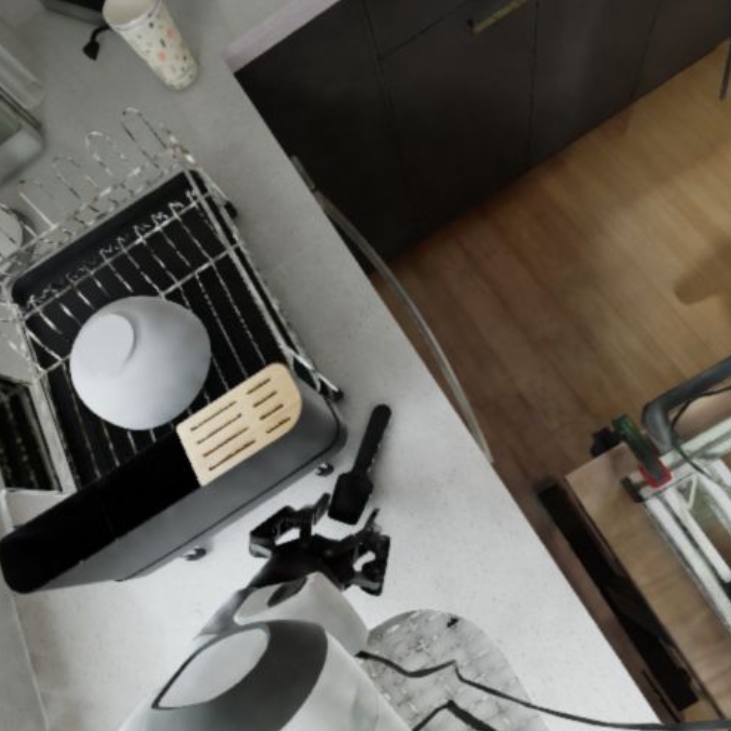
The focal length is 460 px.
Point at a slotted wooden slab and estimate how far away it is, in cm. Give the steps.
Pixel: (272, 415)
Edge pixels: (188, 456), (296, 386)
Size in the image = √((296 − 188)² + (456 − 386)²) = 129 px
Actual size ≈ 11.0 cm
Depth = focal length × actual size / size in the image = 460 × 11.0 / 129 = 39.2 cm
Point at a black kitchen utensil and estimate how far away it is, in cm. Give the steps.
Pixel: (359, 491)
Edge pixels: (342, 521), (381, 404)
Size in the image = √((381 − 342)² + (521 − 404)²) = 123 px
Actual size ≈ 14.9 cm
Depth = focal length × actual size / size in the image = 460 × 14.9 / 123 = 55.7 cm
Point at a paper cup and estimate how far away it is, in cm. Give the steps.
Pixel: (168, 46)
Edge pixels: (137, 51), (171, 17)
Size in the image = √((171 − 137)² + (51 − 17)²) = 48 px
Actual size ≈ 7.3 cm
Depth = focal length × actual size / size in the image = 460 × 7.3 / 48 = 70.0 cm
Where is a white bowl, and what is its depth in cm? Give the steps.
Pixel: (131, 347)
Edge pixels: (109, 421), (169, 301)
Size in the image = √((169 − 109)² + (421 − 301)²) = 134 px
Actual size ≈ 14.5 cm
Depth = focal length × actual size / size in the image = 460 × 14.5 / 134 = 49.8 cm
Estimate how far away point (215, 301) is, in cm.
58.9
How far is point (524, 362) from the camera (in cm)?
149.1
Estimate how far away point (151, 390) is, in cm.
47.4
